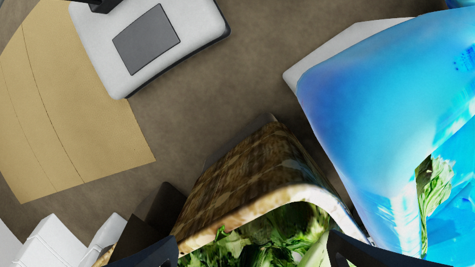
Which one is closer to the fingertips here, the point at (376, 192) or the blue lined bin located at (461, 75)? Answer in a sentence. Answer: The point at (376, 192) sits closer.
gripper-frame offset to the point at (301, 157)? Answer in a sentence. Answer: Move the gripper 124mm to the right, 66mm down and 352mm forward.
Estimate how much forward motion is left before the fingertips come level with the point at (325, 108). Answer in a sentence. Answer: It's 118mm.
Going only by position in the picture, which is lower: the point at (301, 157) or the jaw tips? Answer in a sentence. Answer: In the picture, the jaw tips appear lower than the point at (301, 157).
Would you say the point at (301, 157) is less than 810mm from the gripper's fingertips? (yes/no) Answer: yes
